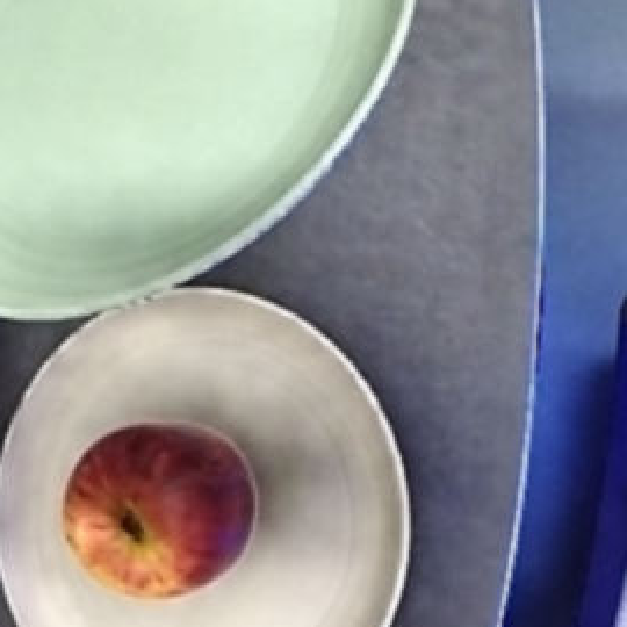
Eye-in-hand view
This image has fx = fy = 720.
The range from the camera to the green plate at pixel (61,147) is 22.0 cm.
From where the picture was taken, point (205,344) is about 31.6 cm away.
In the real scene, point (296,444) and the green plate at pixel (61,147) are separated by 15.1 cm, point to point.
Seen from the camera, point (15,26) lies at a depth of 24.2 cm.
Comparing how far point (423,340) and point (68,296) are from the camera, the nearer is point (68,296).
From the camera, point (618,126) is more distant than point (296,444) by 72.8 cm.
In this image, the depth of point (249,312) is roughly 29.8 cm.
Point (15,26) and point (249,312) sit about 14.8 cm from each other.
